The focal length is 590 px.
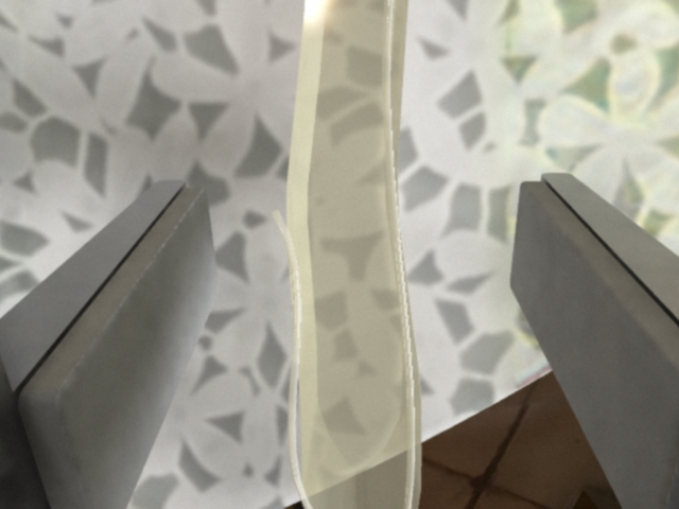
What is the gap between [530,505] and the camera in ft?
3.08

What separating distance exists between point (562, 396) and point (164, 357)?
36.77 inches

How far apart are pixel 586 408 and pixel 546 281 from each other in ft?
0.06

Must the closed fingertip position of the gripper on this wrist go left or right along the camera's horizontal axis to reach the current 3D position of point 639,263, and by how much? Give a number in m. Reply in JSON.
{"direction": "right", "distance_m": 0.026}

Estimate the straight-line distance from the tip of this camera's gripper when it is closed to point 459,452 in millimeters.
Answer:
911

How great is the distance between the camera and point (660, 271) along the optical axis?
0.06 m

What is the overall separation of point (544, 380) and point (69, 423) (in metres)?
0.93

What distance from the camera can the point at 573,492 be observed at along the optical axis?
36.72 inches

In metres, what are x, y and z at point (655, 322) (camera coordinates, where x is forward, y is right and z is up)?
(0.049, 0.027, -0.006)

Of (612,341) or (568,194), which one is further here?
(568,194)

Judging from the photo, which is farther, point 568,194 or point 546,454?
point 546,454

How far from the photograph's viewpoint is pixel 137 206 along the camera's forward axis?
77mm

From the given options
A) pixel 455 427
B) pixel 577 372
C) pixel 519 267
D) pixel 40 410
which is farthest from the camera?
pixel 455 427

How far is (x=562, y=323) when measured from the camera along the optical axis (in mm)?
68

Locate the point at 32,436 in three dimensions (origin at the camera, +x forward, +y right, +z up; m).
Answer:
(0.044, -0.023, -0.014)

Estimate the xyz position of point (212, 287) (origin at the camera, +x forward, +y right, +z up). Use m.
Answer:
(0.089, -0.019, -0.005)

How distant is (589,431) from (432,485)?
0.95 metres

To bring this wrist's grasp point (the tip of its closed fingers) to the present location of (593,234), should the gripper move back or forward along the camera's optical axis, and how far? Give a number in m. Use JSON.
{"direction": "back", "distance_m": 0.023}

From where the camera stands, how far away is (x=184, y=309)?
0.244 feet

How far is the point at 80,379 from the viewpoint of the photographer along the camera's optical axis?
4.7 centimetres

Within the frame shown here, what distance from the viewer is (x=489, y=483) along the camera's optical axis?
0.93 m

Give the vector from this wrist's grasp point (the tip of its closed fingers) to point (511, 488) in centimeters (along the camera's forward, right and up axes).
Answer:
(84.4, 27.0, -37.4)

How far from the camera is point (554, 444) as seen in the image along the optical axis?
3.012 ft

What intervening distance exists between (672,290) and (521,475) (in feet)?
3.20

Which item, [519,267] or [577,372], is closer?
[577,372]

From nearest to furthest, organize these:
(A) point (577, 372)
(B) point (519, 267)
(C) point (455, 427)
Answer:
(A) point (577, 372) < (B) point (519, 267) < (C) point (455, 427)
